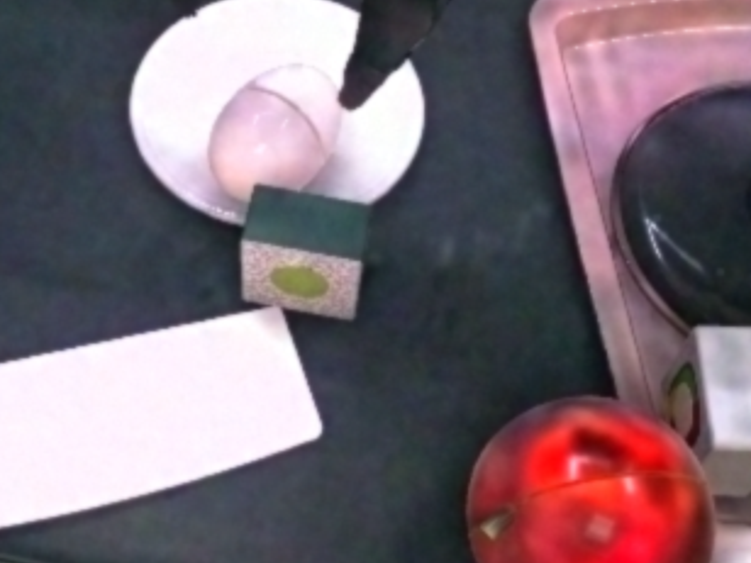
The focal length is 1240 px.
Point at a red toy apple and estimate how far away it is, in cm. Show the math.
Pixel: (576, 432)
Opposite edges: (471, 483), (675, 432)
Apparent size = √((675 - 471)² + (483 - 432)²) = 210 px
Actual size ≈ 5.4 cm
Depth = focal length · actual size / apparent size = 1240 · 5.4 / 210 = 31.9 cm
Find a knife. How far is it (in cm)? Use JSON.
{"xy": [67, 464], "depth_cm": 36.1}
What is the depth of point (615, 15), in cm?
44.8
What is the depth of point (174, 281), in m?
0.40
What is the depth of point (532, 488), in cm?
30.9
